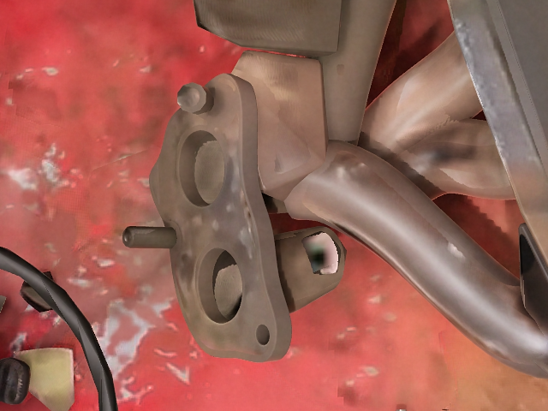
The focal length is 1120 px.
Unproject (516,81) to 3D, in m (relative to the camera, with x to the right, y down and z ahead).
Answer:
(0.122, -0.062, 0.562)

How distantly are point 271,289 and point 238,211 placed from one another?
43 millimetres

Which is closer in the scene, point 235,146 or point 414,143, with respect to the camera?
point 235,146

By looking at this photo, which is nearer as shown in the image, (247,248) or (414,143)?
(247,248)

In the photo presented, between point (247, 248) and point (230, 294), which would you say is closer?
point (247, 248)

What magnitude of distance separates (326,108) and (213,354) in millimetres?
139

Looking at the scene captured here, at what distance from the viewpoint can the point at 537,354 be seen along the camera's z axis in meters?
0.545

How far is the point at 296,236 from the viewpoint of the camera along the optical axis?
576 millimetres

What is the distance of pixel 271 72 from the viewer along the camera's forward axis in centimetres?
56.0

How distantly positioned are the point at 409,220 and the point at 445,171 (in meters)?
0.052

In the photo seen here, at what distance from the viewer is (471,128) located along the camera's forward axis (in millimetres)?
590

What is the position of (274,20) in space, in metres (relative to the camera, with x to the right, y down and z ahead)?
(0.000, -0.091, 0.552)

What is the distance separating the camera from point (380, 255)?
56.9cm

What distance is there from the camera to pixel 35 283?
339 millimetres

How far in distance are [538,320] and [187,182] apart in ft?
0.630

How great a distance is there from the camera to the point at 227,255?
0.581m

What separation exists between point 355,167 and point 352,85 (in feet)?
0.156

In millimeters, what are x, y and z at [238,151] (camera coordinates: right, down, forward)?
(-17, -26, 549)

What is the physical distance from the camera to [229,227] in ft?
1.825

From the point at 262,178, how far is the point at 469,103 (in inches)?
4.86

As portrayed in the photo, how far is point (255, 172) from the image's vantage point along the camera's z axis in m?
0.553
